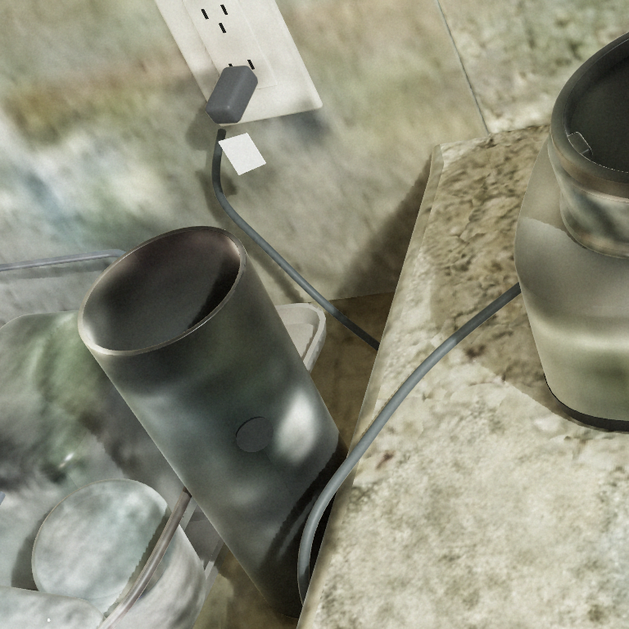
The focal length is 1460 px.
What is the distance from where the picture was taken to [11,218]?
39.17 inches

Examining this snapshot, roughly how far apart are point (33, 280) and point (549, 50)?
0.42 meters

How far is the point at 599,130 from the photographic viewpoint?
619 millimetres

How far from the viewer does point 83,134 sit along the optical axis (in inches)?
36.34

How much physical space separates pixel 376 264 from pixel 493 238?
175 millimetres

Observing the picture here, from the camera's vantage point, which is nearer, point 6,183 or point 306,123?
point 306,123

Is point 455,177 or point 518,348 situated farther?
point 455,177

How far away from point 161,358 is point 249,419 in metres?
0.06

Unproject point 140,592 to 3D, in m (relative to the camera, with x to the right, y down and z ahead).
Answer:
(-0.085, 0.136, 0.717)

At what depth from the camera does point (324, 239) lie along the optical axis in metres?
0.94

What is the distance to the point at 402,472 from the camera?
2.219 feet

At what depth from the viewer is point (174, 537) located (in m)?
0.76

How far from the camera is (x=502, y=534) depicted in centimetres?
62.7

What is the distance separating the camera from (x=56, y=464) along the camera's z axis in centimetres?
79.7

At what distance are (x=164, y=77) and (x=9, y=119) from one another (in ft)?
0.39

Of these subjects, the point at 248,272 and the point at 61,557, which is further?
the point at 61,557

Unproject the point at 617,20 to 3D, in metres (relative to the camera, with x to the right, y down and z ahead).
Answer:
(0.159, -0.155, 0.770)
